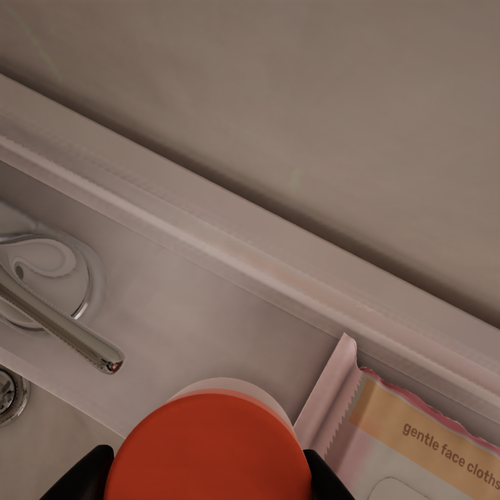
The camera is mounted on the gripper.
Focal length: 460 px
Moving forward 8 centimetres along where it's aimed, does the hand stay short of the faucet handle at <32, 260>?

no

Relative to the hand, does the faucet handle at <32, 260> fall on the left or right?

left

